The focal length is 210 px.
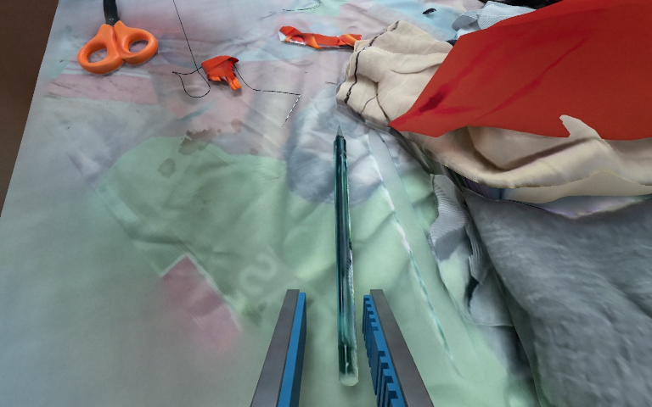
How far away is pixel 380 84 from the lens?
0.514ft

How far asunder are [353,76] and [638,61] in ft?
0.461

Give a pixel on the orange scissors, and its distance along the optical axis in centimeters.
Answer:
[118,51], 18.7 centimeters

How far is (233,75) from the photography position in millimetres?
172

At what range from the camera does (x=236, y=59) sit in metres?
0.183

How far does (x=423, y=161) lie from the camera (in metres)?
0.142

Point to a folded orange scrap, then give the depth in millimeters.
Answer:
(332, 42), 194 millimeters

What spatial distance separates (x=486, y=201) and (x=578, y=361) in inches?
2.57

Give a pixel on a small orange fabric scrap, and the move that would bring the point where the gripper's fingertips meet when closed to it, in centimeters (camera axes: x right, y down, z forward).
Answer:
[219, 68], offset (-9.3, -16.4, 7.4)

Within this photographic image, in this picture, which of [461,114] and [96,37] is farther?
[96,37]

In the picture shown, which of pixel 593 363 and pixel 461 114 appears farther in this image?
pixel 461 114

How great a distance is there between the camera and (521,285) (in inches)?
3.46

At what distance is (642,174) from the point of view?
91 millimetres

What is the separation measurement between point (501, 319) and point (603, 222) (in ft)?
0.219

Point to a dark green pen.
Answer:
(345, 282)

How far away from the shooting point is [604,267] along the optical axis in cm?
9.5

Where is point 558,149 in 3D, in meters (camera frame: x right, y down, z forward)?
(0.101, -0.023, 0.092)

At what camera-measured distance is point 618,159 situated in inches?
3.49

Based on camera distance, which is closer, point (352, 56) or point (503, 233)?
point (503, 233)

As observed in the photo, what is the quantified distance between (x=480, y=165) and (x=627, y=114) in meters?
0.052

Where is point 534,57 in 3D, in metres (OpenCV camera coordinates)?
(0.100, -0.070, 0.101)
